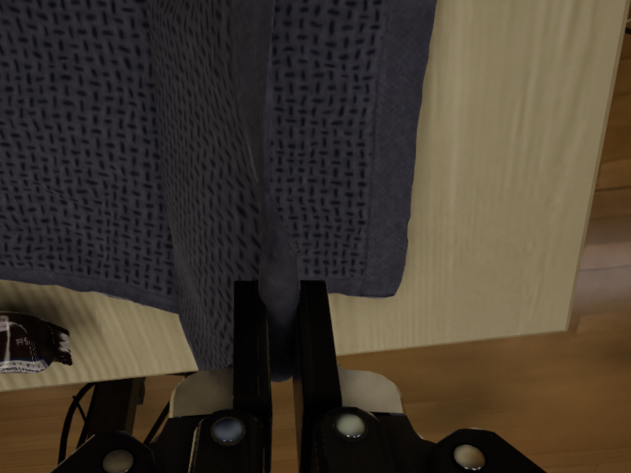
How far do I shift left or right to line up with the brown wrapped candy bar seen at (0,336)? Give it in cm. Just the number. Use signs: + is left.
+10.9
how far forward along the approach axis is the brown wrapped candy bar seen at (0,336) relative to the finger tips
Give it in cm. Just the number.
8.5
